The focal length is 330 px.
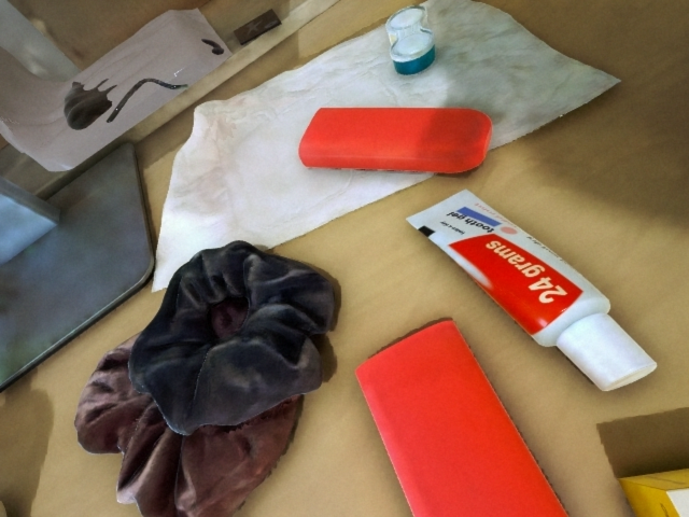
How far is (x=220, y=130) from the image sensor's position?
0.845 ft

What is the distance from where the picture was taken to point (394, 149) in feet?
0.560

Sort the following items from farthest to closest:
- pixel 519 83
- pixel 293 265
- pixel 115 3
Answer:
pixel 115 3, pixel 519 83, pixel 293 265

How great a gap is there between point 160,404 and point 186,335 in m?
0.032

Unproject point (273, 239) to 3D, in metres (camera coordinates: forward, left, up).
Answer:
(0.193, 0.042, 0.011)

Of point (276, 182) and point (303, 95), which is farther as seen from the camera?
point (303, 95)

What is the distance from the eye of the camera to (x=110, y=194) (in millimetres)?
288

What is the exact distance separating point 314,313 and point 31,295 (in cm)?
25.2

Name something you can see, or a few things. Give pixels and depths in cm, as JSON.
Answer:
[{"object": "red case", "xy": [440, 145], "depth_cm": 16.0}]

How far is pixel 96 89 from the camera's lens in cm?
33.7

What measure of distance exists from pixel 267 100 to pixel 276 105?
10 mm

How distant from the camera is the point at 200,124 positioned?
25.2 centimetres

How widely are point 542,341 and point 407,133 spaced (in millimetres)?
117

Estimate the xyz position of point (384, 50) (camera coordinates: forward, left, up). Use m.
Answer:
(0.252, -0.031, 0.161)

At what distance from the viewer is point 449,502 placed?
3.51 inches

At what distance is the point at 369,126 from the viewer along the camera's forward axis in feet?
0.601

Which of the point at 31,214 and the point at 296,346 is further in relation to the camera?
the point at 31,214

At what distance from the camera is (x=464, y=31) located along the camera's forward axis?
221 mm
